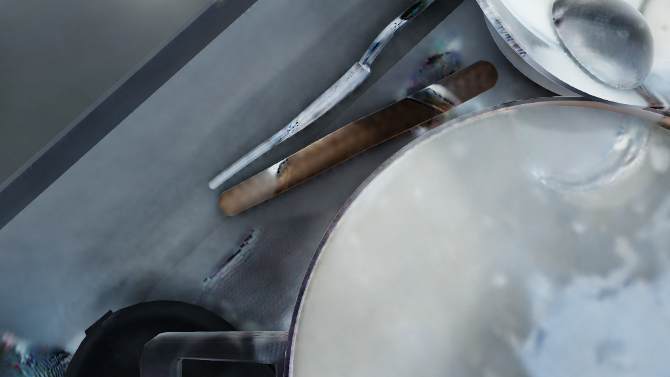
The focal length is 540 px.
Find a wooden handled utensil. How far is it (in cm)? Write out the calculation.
Location: (303, 165)
Endpoints: (219, 205), (495, 69)
Span in the image = √((495 - 219)² + (205 - 69)²) = 308 px
True span ≈ 16.9 cm
Distance = focal length · true span / span in the image = 540 · 16.9 / 308 = 29.6 cm
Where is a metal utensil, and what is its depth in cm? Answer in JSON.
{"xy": [341, 87], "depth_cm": 30.7}
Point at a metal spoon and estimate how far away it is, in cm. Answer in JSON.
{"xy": [593, 33], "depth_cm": 18.7}
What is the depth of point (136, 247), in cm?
30.3
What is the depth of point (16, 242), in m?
0.215
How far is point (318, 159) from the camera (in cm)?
29.5
